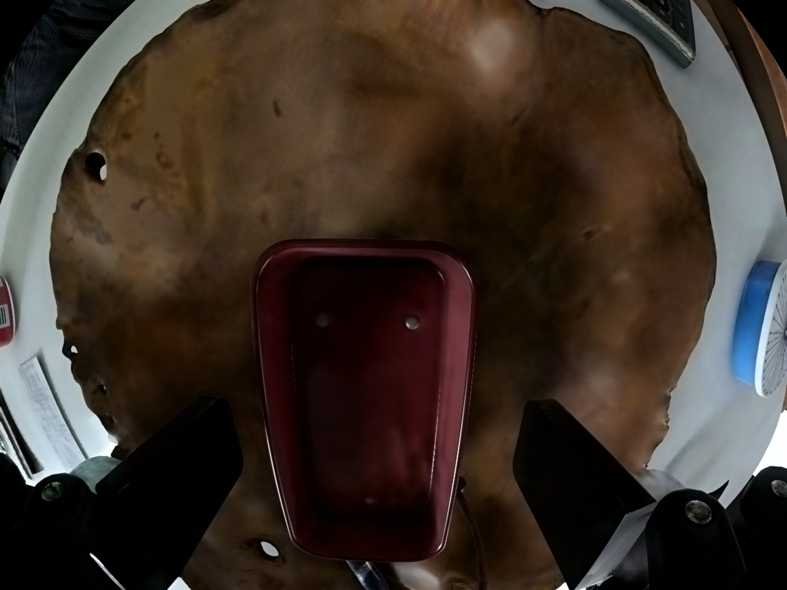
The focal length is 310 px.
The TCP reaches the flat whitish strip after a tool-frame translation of 24.5 cm left, 10.9 cm down and 4.6 cm forward.
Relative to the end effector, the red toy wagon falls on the left.
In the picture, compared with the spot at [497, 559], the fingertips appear higher.
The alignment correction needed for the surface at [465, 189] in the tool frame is 2.7 cm right and 6.0 cm up.
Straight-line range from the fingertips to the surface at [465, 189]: 7.4 cm.
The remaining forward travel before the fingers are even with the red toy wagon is 1.4 cm.
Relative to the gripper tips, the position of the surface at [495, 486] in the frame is lower.
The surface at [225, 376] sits 6.5 cm from the gripper's fingertips.
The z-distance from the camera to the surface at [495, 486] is 11.1 cm.
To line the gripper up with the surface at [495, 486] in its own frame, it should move 4.9 cm right and 5.7 cm down.
